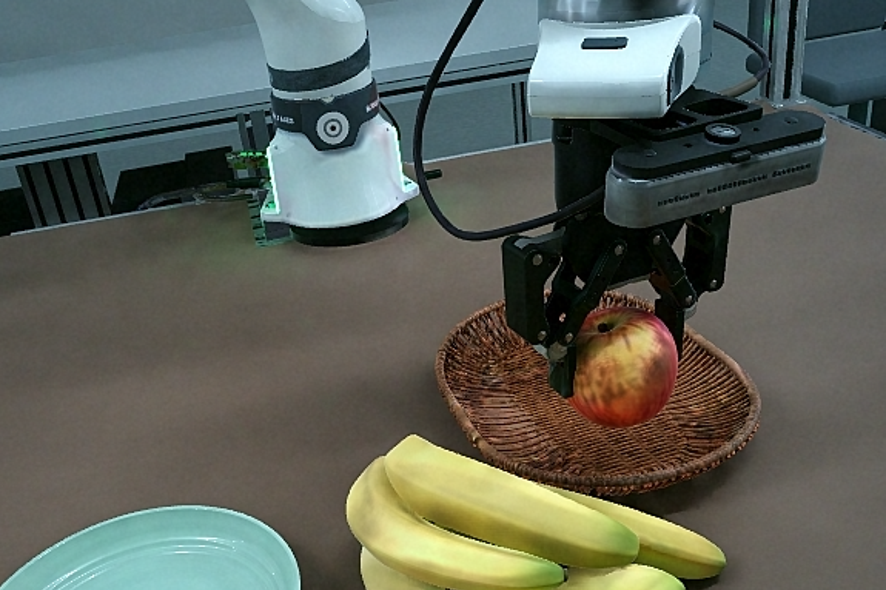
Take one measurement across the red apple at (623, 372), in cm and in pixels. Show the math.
Physical size ~ 7.4 cm
Opposite edges: (617, 427), (632, 306)
Apparent size = sqrt((632 - 617)**2 + (427 - 306)**2) = 122 px
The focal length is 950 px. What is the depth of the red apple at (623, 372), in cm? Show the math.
Depth = focal length * physical size / apparent size = 950 * 7.4 / 122 = 57.6 cm
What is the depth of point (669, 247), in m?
0.547
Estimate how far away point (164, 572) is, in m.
0.624
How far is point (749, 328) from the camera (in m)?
0.808
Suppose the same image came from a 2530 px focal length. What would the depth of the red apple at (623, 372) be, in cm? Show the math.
Depth = focal length * physical size / apparent size = 2530 * 7.4 / 122 = 153.5 cm
